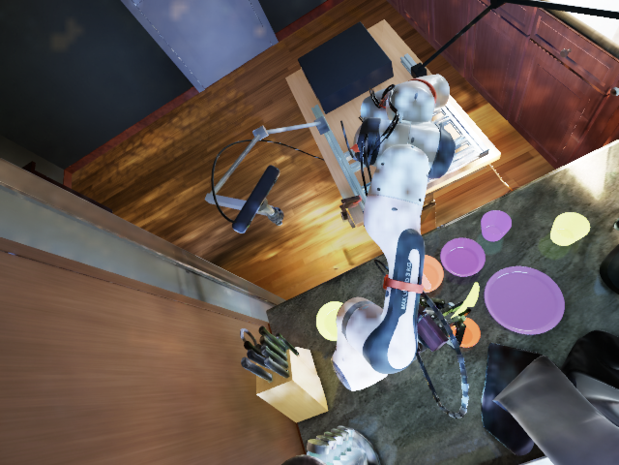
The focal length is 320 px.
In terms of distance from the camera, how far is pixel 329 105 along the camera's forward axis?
5.014 ft

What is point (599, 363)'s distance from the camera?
2.531 ft

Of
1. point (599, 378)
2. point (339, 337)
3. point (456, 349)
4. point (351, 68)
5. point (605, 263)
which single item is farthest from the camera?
point (351, 68)

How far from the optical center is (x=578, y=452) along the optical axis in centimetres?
43.1

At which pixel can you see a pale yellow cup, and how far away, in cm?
(573,224), 89.3 cm

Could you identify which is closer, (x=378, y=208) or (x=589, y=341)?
(x=378, y=208)

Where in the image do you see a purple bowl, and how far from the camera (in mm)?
(454,251), 1011 mm

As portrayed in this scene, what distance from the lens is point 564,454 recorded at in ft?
1.481

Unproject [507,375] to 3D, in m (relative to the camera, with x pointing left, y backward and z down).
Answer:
(-0.516, -0.843, 0.373)

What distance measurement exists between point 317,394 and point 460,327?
45.2cm

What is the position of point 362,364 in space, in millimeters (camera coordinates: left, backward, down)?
(-104, -640, 262)

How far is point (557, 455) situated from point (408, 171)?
1.580ft

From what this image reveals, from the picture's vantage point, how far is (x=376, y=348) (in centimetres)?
54.7

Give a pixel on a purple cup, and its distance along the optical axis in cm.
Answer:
(502, 223), 96.2 cm

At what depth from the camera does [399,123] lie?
688 mm

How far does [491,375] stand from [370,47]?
1417mm

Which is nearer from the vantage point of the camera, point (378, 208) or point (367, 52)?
point (378, 208)

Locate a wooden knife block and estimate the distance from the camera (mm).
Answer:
(302, 402), 898 mm

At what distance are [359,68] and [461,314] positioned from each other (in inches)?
47.34

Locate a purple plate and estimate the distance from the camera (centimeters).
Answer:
(526, 294), 89.5 centimeters

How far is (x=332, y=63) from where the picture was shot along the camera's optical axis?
5.131 feet

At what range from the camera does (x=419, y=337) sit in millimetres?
658
